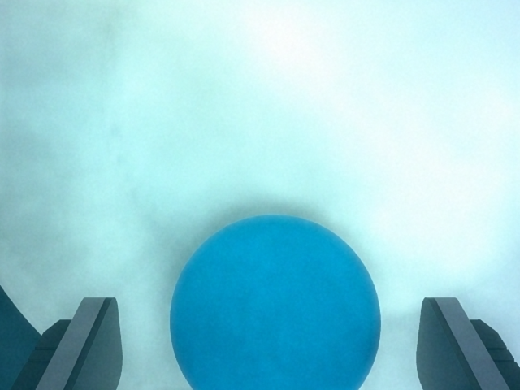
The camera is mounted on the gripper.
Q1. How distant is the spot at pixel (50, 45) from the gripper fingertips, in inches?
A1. Approximately 3.3 in.

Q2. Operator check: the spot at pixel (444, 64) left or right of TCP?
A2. right

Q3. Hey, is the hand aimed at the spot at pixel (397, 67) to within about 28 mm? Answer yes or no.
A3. No.

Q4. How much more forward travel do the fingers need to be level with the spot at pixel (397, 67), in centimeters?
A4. It's 2.7 cm.

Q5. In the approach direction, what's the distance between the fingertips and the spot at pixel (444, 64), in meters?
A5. Roughly 0.027 m ahead of the tips.

